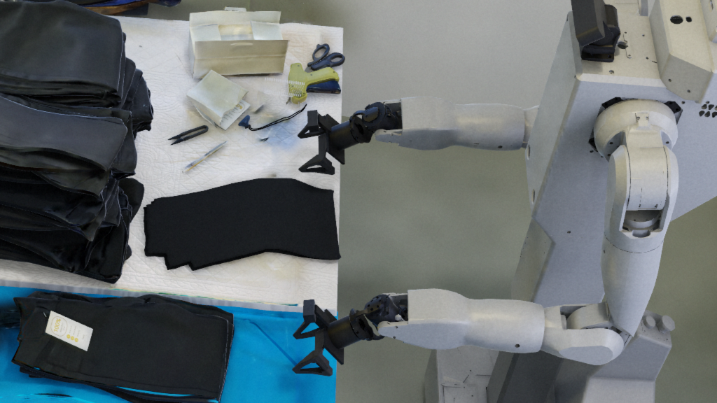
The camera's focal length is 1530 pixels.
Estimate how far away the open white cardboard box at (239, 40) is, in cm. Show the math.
True size: about 22.9 cm
Opposite edges: (188, 44), (282, 37)
Apparent size = sqrt((282 - 188)^2 + (44 - 37)^2) = 94 px
Depth = focal length * true size / apparent size = 1530 * 22.9 / 94 = 372.7 cm
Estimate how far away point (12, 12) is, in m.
3.320
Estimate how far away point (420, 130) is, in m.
3.353
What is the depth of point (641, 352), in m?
3.583
